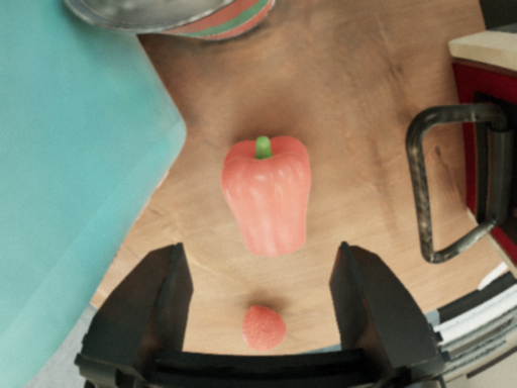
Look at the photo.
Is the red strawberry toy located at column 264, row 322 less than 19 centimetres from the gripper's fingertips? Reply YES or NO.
YES
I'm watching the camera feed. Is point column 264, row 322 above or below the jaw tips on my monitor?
below
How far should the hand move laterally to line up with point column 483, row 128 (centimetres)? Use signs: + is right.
+11.2
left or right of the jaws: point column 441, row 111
right
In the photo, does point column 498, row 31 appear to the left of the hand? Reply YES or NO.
NO
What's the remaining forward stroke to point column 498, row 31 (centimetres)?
6.1
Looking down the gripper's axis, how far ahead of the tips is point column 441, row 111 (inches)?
1.1
